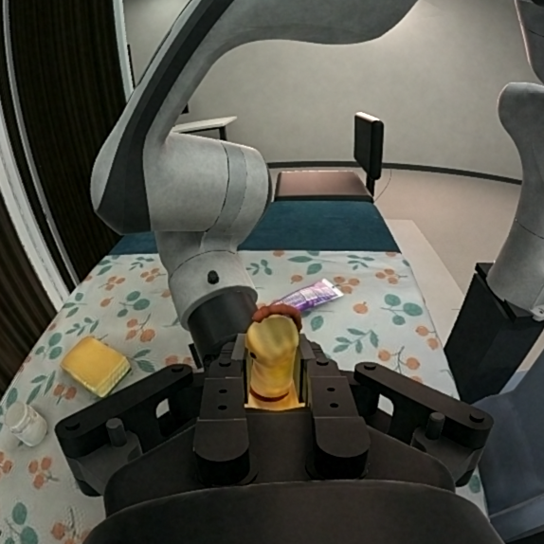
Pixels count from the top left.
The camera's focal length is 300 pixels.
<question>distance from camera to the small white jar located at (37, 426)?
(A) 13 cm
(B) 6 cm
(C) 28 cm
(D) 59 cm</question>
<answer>C</answer>
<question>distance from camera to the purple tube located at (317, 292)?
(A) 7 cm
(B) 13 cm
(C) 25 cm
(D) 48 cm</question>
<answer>D</answer>
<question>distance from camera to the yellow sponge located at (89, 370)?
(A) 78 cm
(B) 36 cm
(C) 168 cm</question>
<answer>B</answer>
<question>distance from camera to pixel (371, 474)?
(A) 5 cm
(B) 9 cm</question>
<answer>A</answer>
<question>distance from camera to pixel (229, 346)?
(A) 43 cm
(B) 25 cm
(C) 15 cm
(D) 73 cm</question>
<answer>C</answer>
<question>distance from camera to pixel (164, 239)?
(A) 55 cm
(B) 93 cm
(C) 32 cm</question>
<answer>C</answer>
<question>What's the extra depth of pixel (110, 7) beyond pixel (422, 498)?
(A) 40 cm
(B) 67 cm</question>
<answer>B</answer>
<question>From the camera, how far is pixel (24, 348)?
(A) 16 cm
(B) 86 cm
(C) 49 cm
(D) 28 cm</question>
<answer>C</answer>
